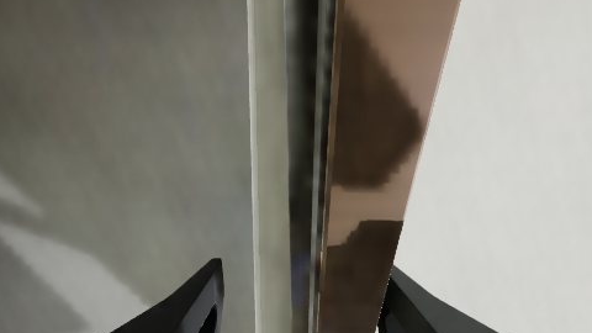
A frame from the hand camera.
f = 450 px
* **the thin rectangular panel located at (349, 56) distance from lens (m):** 0.048
* **more distant: point (332, 88) or point (411, 294):** point (411, 294)
* **point (221, 299) depth (from camera) (m):** 0.142
* **point (179, 328) depth (m):** 0.094
* **estimated depth of point (334, 197) (m):** 0.064
* **depth reading for point (287, 77) (m):** 0.075
* **point (334, 197) distance from the thin rectangular panel located at (349, 56) (m):** 0.022
